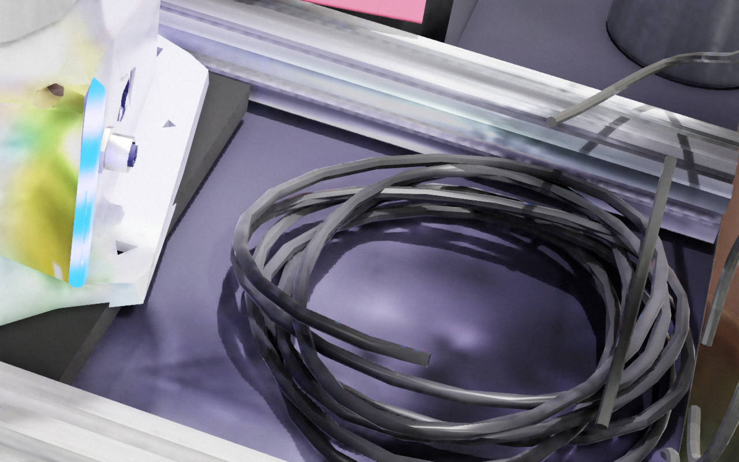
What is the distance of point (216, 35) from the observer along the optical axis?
2.321ft

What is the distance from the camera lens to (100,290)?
581 mm

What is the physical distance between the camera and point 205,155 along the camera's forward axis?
0.66 metres

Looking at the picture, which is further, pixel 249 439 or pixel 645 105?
pixel 645 105

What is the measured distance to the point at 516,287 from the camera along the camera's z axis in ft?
2.17

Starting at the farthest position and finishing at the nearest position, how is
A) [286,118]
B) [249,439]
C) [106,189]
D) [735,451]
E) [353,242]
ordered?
1. [735,451]
2. [286,118]
3. [353,242]
4. [106,189]
5. [249,439]

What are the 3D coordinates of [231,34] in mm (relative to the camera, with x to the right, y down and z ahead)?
(-58, -83, 710)

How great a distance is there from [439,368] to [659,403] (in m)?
0.08

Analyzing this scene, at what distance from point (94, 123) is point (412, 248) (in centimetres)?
16.9

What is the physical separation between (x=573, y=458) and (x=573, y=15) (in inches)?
12.28

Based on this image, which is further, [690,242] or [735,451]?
[735,451]

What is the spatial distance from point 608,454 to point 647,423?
2.0 centimetres

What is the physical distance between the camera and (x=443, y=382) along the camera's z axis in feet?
2.00

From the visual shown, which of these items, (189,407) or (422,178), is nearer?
(189,407)

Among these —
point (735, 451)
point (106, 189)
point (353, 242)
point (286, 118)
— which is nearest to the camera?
point (106, 189)

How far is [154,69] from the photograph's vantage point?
0.68 m

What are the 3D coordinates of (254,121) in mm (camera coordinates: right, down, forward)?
(-49, -47, 718)

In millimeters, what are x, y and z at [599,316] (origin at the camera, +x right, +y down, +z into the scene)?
(89, 33, 655)

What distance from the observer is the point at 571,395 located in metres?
0.55

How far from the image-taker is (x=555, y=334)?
2.106 ft

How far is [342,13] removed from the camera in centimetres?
74.0

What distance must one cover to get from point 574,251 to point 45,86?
227 mm

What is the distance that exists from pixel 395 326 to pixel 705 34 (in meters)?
0.25
